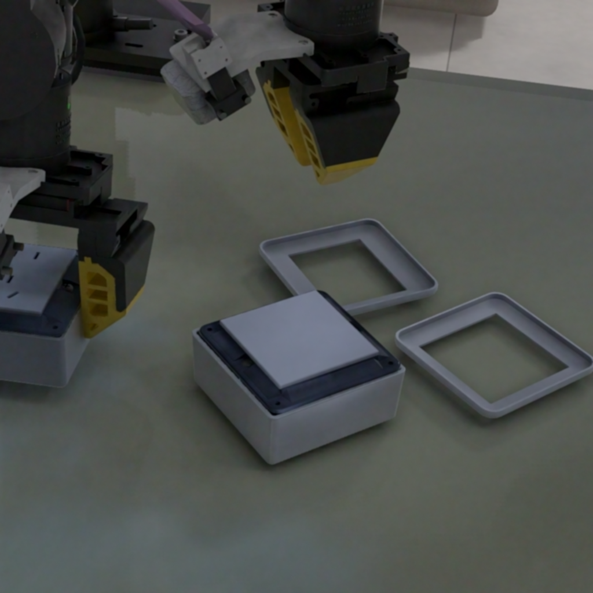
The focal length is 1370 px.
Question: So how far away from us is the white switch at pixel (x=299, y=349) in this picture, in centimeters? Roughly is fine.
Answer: 73 centimeters

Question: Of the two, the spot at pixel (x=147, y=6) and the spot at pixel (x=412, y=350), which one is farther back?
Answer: The spot at pixel (x=147, y=6)

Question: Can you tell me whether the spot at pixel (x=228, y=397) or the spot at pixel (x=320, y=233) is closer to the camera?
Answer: The spot at pixel (x=228, y=397)

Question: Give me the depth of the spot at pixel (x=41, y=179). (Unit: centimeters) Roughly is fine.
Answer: 70 centimeters

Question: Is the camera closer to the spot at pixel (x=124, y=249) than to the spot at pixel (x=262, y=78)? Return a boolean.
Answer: True

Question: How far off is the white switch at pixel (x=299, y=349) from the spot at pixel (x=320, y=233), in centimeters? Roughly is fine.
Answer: 18 centimeters

